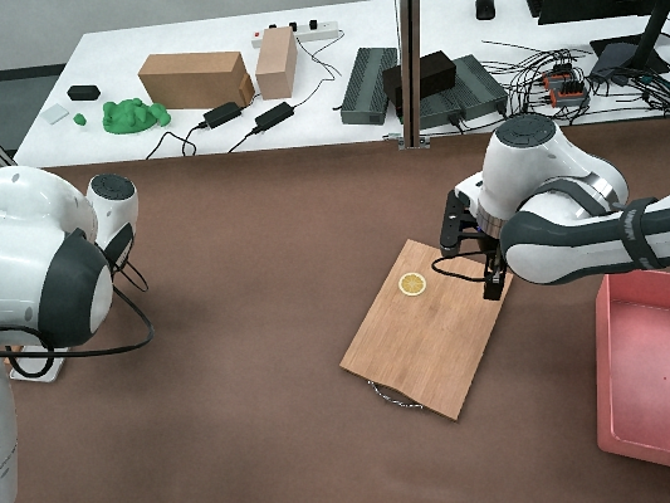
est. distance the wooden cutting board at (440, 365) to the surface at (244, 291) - 46.1 cm
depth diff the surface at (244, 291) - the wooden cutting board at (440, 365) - 17.9 cm
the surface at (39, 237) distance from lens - 45.6 cm
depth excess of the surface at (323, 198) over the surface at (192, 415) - 27.7 cm
